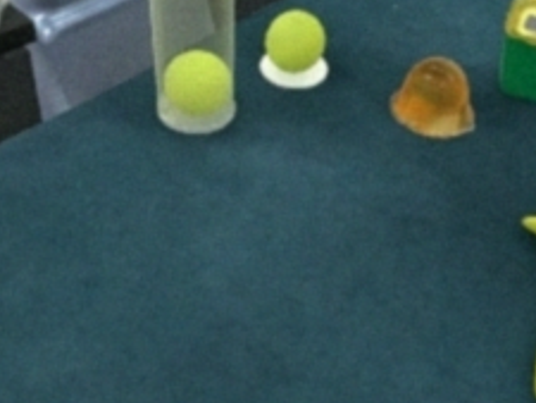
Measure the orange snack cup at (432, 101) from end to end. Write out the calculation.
Actual span ≈ 7.8 cm
Endpoints: (432, 57), (432, 135)
Span in pixels = 135 - 57 = 78 px
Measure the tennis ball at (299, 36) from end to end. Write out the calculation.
Actual span ≈ 6.2 cm
Endpoints: (274, 63), (316, 20)
Span in pixels = √((316 - 274)² + (63 - 20)²) = 60 px
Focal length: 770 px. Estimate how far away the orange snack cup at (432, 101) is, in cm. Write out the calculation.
Depth = focal length × actual span / span in pixels = 770 × 7.8 / 78 = 77.0 cm
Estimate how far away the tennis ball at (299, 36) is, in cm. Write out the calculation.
Depth = focal length × actual span / span in pixels = 770 × 6.2 / 60 = 79.6 cm
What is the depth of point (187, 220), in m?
0.646
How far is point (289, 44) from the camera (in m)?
0.779
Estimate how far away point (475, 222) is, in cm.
69.2
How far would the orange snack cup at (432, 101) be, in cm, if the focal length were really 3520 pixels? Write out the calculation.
Depth = focal length × actual span / span in pixels = 3520 × 7.8 / 78 = 352.0 cm
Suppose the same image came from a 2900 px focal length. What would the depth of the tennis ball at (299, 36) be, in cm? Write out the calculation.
Depth = focal length × actual span / span in pixels = 2900 × 6.2 / 60 = 299.7 cm
